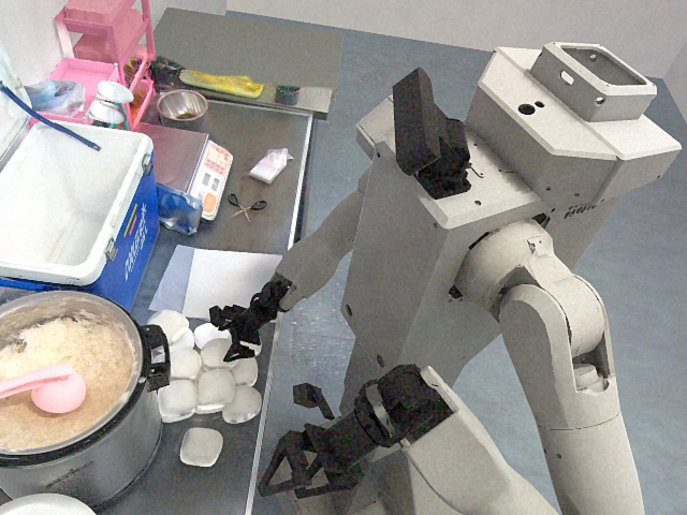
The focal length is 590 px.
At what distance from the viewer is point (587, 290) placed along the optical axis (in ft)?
2.62

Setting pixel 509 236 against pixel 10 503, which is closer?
pixel 509 236

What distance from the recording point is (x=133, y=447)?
121.9 centimetres

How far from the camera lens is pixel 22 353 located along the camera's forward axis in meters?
1.25

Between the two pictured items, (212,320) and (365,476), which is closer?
(212,320)

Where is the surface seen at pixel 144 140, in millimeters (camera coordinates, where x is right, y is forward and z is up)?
(-524, 1547, 309)

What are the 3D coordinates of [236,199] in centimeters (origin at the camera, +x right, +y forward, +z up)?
(-35.1, 193.3, 19.2)

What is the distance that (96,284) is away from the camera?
129.6 cm

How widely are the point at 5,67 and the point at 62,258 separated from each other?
51.6cm

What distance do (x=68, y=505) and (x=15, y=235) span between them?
703 mm

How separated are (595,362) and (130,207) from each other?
109.5cm

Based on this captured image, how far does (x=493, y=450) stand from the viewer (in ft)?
2.39

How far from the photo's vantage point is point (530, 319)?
787 millimetres

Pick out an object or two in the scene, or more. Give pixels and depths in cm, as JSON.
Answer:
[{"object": "large round rice container", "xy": [12, 313], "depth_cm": 121.6}, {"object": "steel rice cooker", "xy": [116, 462], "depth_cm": 118.8}, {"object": "pink plastic rice scoop", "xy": [54, 383], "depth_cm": 116.8}, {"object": "wrapped rice packet", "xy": [208, 359], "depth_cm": 146.3}]

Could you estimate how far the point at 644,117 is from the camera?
0.86 meters

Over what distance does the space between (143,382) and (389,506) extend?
1.06 meters

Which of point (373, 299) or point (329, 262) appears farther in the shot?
point (329, 262)

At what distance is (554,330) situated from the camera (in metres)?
0.76
